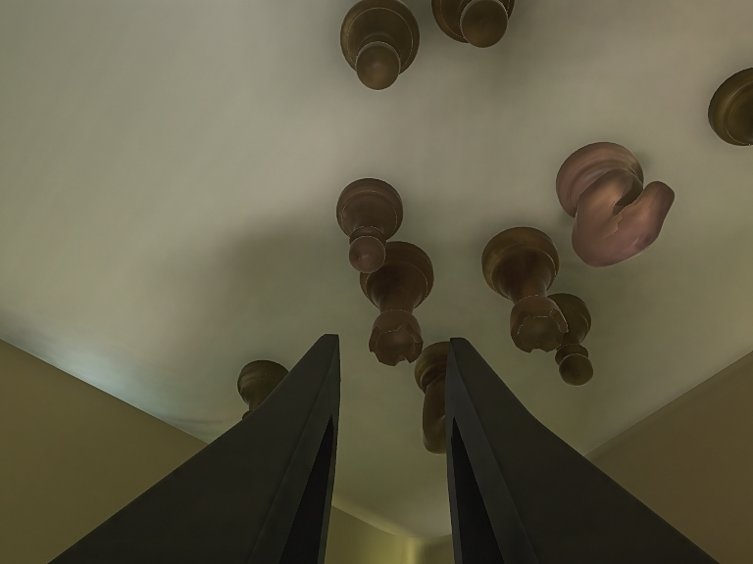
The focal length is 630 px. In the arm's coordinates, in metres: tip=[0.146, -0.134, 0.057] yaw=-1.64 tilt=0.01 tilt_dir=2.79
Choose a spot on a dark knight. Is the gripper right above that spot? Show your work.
Dark knight: at (601, 212)
Spot straight below the gripper: (394, 313)
Error right in the image: about 0.034 m
Error up in the image: about 0.029 m
Image right, in the arm's axes = (cos(yaw), sin(yaw)) = (cos(-1.64), sin(-1.64)) = (-0.069, -0.998)
Image up, in the arm's axes = (-sin(yaw), cos(yaw)) = (0.998, -0.069)
Move = error right * image right + error up * image up = 0.034 * (-0.069, -0.998) + 0.029 * (0.998, -0.069) = (0.027, -0.036) m
New position = tip + move = (0.146, -0.134) + (0.027, -0.036) = (0.173, -0.170) m
Distance to move = sqrt(0.027^2 + (-0.036)^2) = 0.045 m
Lined up (within 0.02 m)? 0.045 >= 0.02, so no
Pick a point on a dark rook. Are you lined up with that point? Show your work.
Dark rook: at (403, 296)
Spot straight below the gripper: (394, 313)
Error right in the image: about 0.001 m
Error up in the image: about 0.008 m
Image right, in the arm's axes = (cos(yaw), sin(yaw)) = (cos(-1.64), sin(-1.64)) = (-0.069, -0.998)
Image up, in the arm's axes = (-sin(yaw), cos(yaw)) = (0.998, -0.069)
Move = error right * image right + error up * image up = 0.001 * (-0.069, -0.998) + 0.008 * (0.998, -0.069) = (0.008, -0.002) m
New position = tip + move = (0.146, -0.134) + (0.008, -0.002) = (0.154, -0.136) m
Distance to move = sqrt(0.008^2 + (-0.002)^2) = 0.008 m
Lined up (within 0.02 m)? 0.008 < 0.02, so yes
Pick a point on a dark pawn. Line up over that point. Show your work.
Dark pawn: at (374, 41)
Spot straight below the gripper: (394, 313)
Error right in the image: about -0.005 m
Error up in the image: about 0.056 m
Image right, in the arm's axes = (cos(yaw), sin(yaw)) = (cos(-1.64), sin(-1.64)) = (-0.069, -0.998)
Image up, in the arm's axes = (-sin(yaw), cos(yaw)) = (0.998, -0.069)
Move = error right * image right + error up * image up = -0.005 * (-0.069, -0.998) + 0.056 * (0.998, -0.069) = (0.056, 0.001) m
New position = tip + move = (0.146, -0.134) + (0.056, 0.001) = (0.202, -0.133) m
Distance to move = sqrt(0.056^2 + 0.001^2) = 0.056 m
Lined up to begin with (within 0.02 m)? 0.056 >= 0.02, so no
